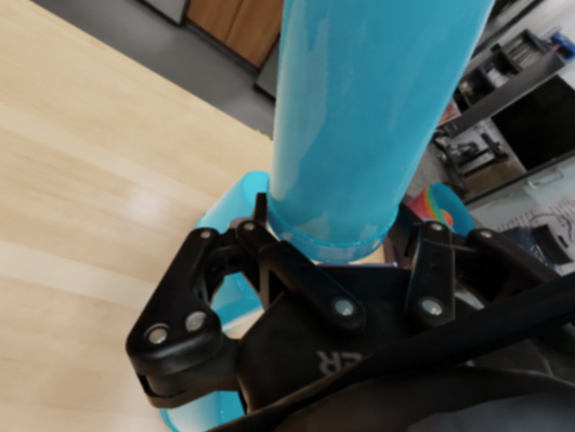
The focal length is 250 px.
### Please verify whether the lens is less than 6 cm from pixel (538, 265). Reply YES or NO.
NO

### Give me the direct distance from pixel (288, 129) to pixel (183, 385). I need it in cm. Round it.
9 cm or so.

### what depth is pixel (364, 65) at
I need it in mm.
Around 64 mm.

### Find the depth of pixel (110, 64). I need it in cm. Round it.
Pixel (110, 64) sits about 35 cm away.

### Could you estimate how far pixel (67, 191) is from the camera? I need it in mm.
It's 252 mm away.

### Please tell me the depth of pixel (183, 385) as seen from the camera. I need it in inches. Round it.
3 in or so.

